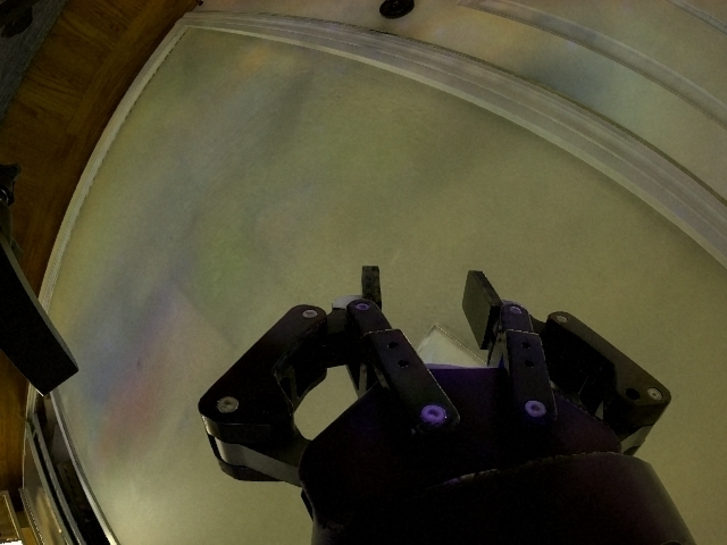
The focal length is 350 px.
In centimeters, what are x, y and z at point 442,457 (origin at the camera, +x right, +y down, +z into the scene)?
(1.7, 4.0, 6.8)

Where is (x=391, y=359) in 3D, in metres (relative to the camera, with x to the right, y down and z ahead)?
(0.007, 0.023, 0.090)

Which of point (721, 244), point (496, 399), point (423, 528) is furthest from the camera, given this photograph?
point (721, 244)

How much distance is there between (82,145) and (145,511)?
1.17 m

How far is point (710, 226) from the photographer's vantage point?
24.8 centimetres

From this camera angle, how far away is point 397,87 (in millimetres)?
457

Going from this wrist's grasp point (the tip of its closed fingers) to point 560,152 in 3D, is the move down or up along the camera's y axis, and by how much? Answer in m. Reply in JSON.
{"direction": "up", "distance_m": 0.148}

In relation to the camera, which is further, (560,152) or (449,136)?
(449,136)

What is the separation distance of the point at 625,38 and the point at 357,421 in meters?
0.58

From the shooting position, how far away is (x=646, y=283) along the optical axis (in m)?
0.29

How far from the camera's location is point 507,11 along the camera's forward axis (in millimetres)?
412

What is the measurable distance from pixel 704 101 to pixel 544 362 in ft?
1.68

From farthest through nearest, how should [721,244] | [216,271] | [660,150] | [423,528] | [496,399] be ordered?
[216,271] > [660,150] > [721,244] > [496,399] > [423,528]

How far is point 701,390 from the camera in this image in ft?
0.78

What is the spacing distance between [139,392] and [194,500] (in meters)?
0.25

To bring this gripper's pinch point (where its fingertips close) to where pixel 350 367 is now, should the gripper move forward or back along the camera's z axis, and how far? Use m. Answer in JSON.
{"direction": "back", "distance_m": 0.046}

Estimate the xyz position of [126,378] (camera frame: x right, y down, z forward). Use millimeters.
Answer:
(-524, 235, 627)

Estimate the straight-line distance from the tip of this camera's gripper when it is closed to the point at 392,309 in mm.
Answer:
237

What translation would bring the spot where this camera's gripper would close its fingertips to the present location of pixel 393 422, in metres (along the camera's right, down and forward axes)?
(-0.021, 0.029, -0.094)

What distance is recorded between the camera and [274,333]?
0.346 ft

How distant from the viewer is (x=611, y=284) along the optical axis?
30.6cm

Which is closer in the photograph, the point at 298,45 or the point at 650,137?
the point at 650,137

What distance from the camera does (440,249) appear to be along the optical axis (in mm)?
394

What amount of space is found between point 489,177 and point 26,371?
45.4 centimetres

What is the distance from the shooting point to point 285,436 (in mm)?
76

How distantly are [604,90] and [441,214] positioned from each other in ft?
0.92

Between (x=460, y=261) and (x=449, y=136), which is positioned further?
(x=449, y=136)
